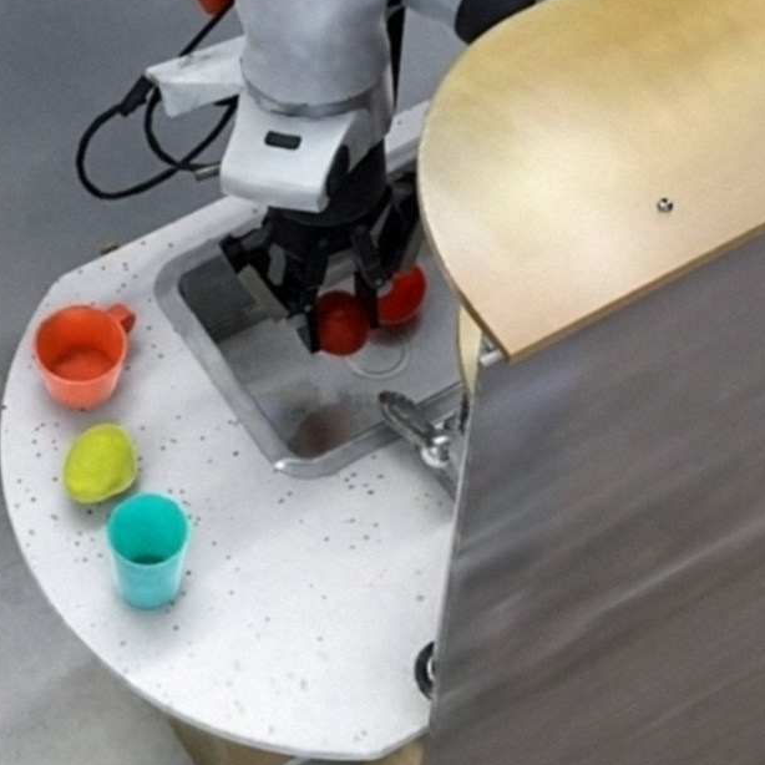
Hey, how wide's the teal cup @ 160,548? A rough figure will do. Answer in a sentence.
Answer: I'd put it at 4 centimeters.
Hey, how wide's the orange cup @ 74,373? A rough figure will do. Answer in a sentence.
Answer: I'd put it at 6 centimeters.
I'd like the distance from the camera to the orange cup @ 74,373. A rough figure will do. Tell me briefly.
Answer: Around 181 centimeters.
